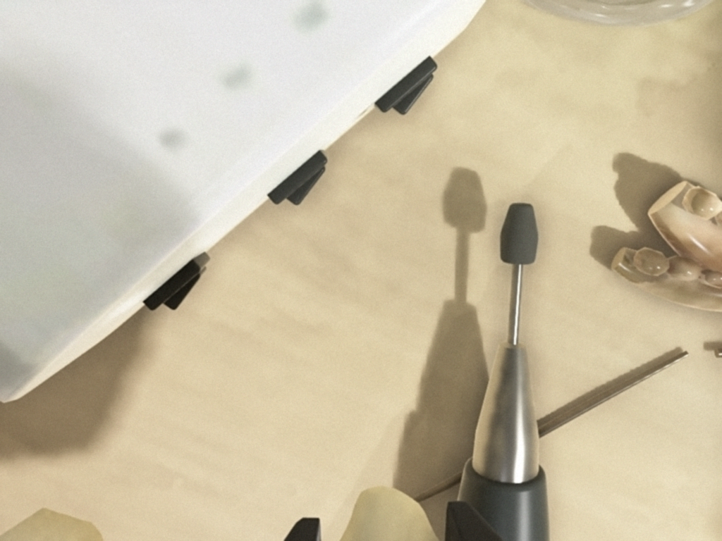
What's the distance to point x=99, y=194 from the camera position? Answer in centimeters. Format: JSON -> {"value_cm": 9.4}
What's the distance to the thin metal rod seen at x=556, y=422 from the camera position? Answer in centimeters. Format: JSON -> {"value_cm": 18.1}
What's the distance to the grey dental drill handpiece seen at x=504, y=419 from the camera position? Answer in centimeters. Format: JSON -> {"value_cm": 16.4}
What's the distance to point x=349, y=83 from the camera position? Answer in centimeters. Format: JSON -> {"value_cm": 8.7}
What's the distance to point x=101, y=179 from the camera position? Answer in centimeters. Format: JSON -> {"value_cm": 9.3}
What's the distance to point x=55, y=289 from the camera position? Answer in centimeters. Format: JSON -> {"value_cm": 10.2}
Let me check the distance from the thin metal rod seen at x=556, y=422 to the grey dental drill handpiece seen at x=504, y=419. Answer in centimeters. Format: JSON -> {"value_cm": 2.5}
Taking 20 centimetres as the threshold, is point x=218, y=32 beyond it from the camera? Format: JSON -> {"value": false}
